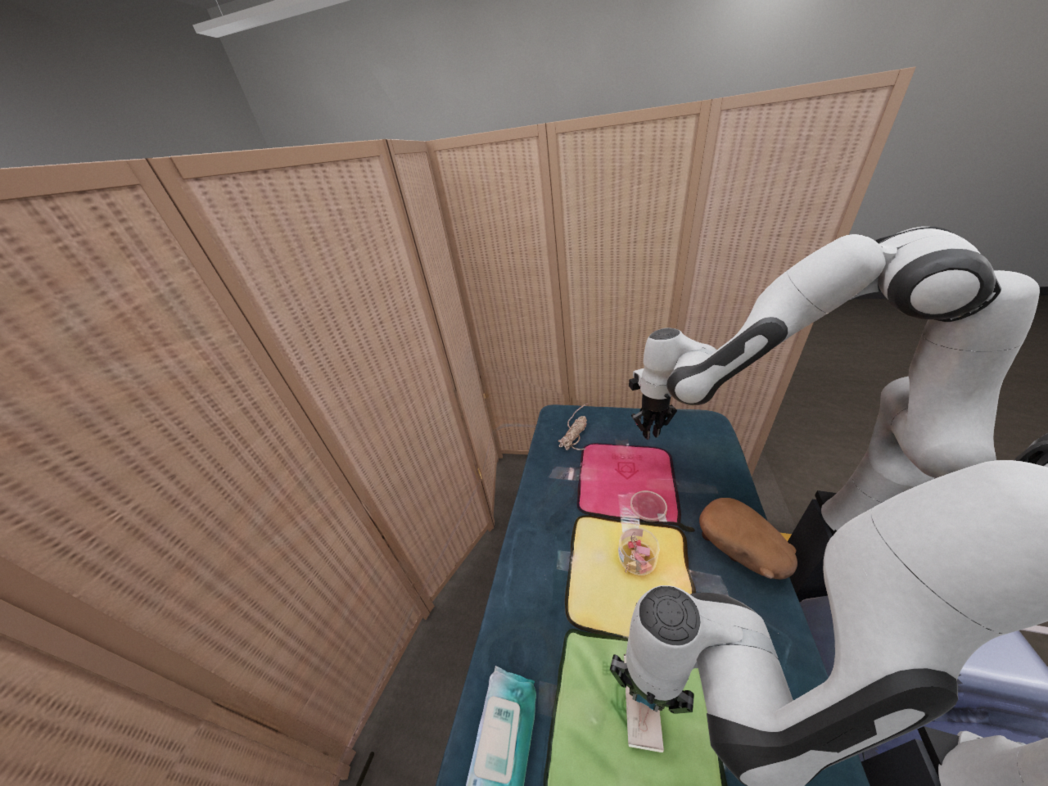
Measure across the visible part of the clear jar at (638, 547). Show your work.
True size ≈ 11.2 cm
Edges: (633, 573), (642, 527)
Size in pixels = √((642 - 633)² + (573 - 527)²) = 47 px
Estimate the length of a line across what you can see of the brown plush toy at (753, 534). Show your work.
True size ≈ 12.5 cm
Edges: (733, 560), (765, 519)
Size in pixels = √((765 - 733)² + (560 - 519)²) = 52 px
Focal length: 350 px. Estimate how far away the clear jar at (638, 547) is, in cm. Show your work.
Distance from the camera = focal length · true size / size in pixels = 350 · 11.2 / 47 = 83.4 cm
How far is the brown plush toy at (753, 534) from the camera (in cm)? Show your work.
Distance from the camera = focal length · true size / size in pixels = 350 · 12.5 / 52 = 84.1 cm
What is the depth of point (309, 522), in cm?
93.9
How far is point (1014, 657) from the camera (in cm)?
63.5
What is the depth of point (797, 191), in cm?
118.1
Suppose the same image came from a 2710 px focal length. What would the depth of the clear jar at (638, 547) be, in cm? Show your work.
Distance from the camera = focal length · true size / size in pixels = 2710 · 11.2 / 47 = 645.8 cm
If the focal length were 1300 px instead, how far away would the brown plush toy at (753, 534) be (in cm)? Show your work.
Distance from the camera = focal length · true size / size in pixels = 1300 · 12.5 / 52 = 312.5 cm
